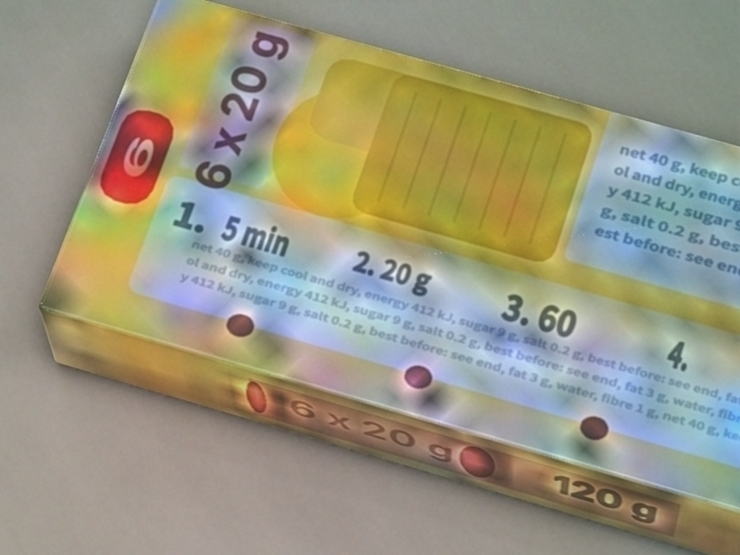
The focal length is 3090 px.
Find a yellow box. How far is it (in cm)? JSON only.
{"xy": [509, 266], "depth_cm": 58.5}
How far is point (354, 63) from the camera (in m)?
0.603
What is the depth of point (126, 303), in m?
0.585
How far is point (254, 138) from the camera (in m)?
0.597
